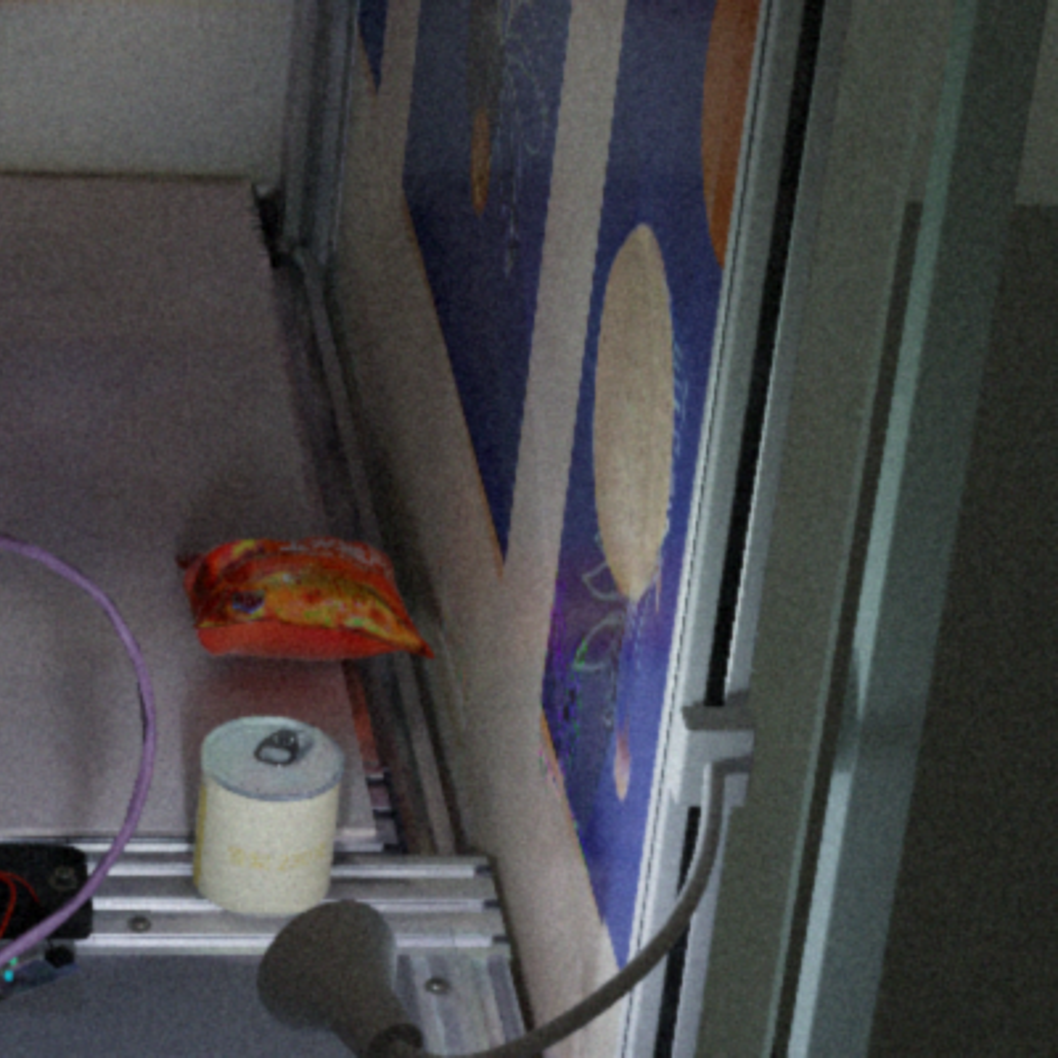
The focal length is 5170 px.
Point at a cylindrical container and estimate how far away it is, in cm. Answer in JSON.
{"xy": [286, 771], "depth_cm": 257.4}
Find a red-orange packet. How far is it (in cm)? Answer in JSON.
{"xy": [242, 614], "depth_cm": 274.2}
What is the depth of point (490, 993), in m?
2.56
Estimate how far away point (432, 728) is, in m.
2.88
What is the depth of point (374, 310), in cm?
310.7
